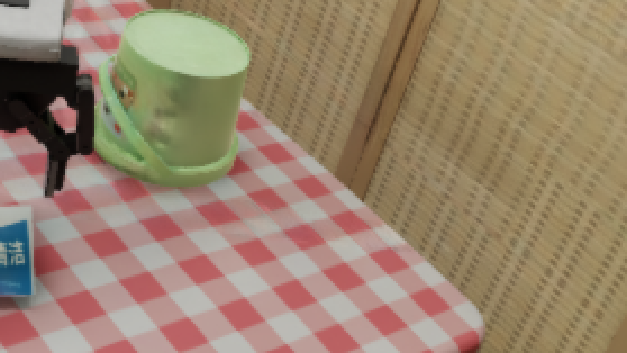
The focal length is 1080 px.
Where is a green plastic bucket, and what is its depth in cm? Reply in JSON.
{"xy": [162, 82], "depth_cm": 98.5}
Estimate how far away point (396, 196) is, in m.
1.517
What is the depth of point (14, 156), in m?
1.005
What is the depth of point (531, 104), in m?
1.322
